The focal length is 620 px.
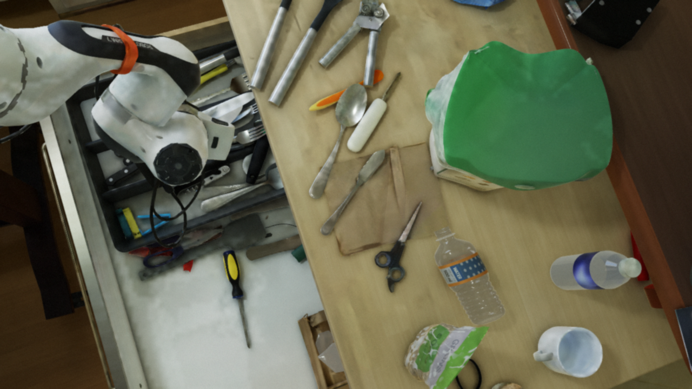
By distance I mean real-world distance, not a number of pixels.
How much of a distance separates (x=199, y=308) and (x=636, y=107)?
2.909 feet

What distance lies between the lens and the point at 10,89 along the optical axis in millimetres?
660

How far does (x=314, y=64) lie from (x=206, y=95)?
0.281 m

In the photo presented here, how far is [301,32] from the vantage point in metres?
1.167

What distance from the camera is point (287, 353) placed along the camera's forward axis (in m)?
1.246

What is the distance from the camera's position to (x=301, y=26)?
46.04 inches

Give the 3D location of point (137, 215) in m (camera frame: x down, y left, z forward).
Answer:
(0.043, 0.418, 1.246)

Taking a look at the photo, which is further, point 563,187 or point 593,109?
point 563,187

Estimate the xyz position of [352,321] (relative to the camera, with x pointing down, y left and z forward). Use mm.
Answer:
(220, -11, 1083)

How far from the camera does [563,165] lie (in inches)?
37.49

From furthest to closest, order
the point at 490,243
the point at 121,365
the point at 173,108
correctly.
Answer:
the point at 490,243 → the point at 121,365 → the point at 173,108

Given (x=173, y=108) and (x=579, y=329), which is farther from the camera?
(x=579, y=329)

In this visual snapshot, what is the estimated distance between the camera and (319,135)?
1.136 metres

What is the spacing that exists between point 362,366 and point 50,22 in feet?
5.259

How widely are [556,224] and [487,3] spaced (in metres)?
0.444

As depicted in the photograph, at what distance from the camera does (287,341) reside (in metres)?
1.250

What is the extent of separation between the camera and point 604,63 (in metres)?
1.061
